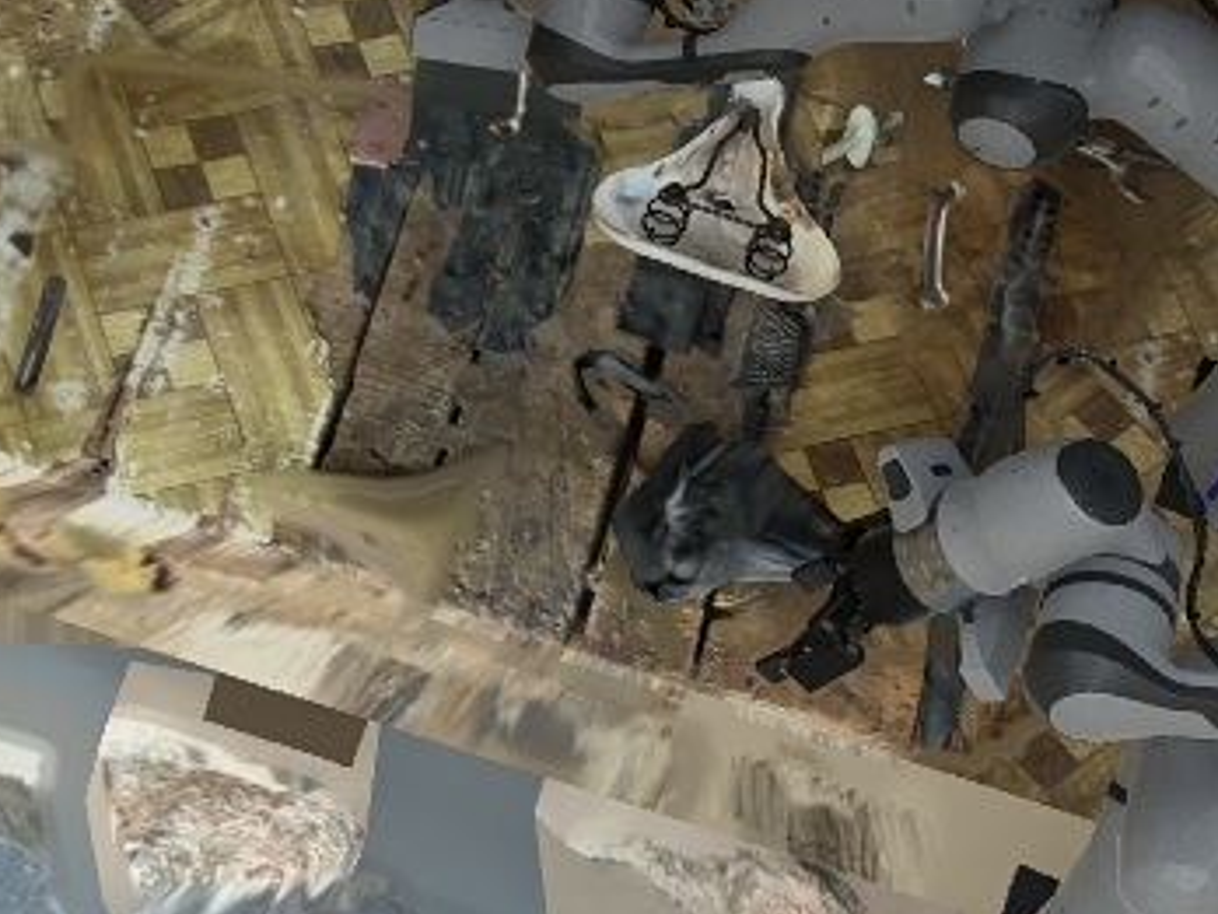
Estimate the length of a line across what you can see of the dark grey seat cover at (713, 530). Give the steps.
Physical span ≈ 14.2 cm
Edge pixels: (650, 472), (768, 581)
Span in the image = sqrt((768 - 650)^2 + (581 - 472)^2) = 161 px
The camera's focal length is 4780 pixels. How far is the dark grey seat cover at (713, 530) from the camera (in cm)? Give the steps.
Depth = focal length * physical span / span in the image = 4780 * 14.2 / 161 = 421.6 cm
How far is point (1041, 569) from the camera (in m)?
3.399
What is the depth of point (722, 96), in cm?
442.8
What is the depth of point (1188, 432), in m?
4.273
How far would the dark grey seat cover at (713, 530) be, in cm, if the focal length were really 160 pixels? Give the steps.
Depth = focal length * physical span / span in the image = 160 * 14.2 / 161 = 14.1 cm
